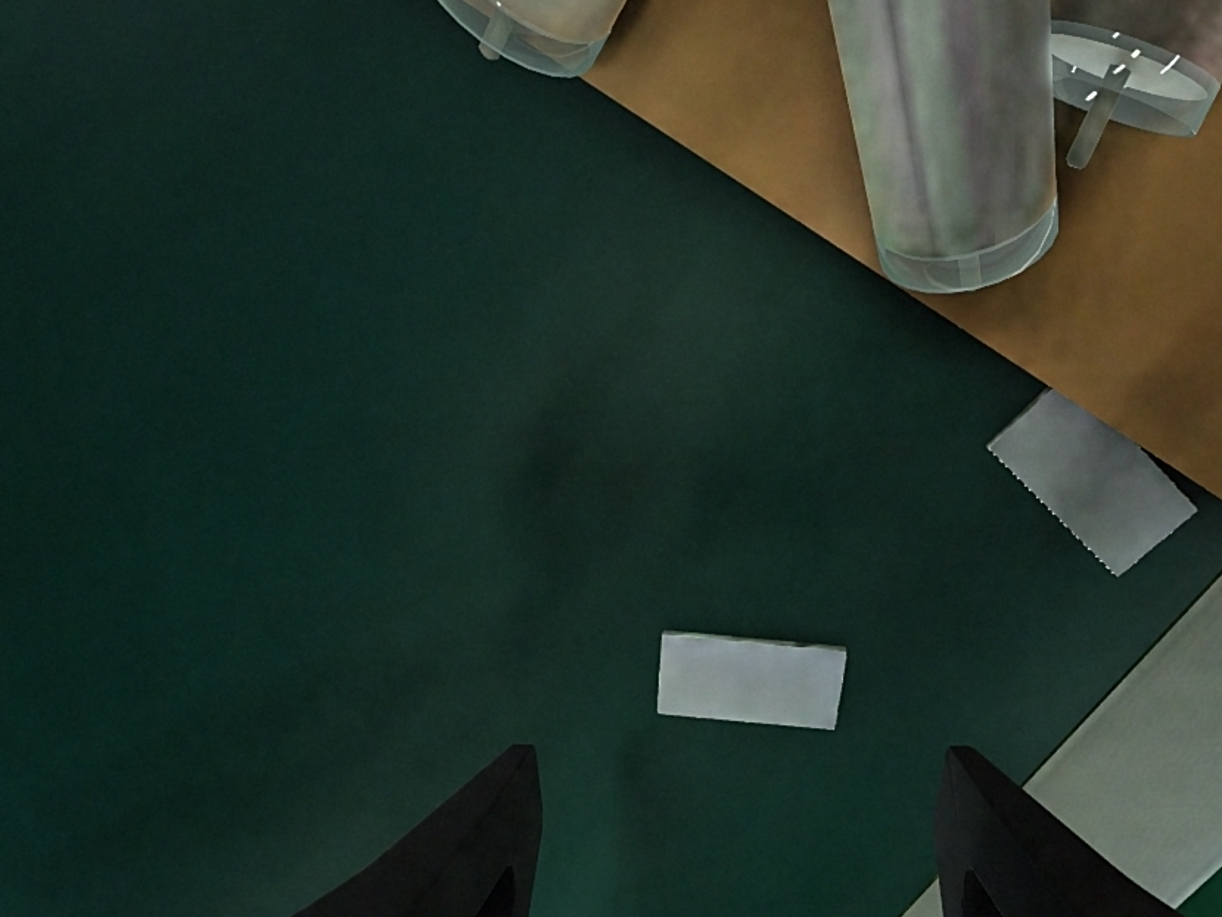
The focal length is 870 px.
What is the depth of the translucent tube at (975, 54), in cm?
8.3
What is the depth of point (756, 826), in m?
0.155
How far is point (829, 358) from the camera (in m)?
0.123
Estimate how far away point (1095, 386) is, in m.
0.117
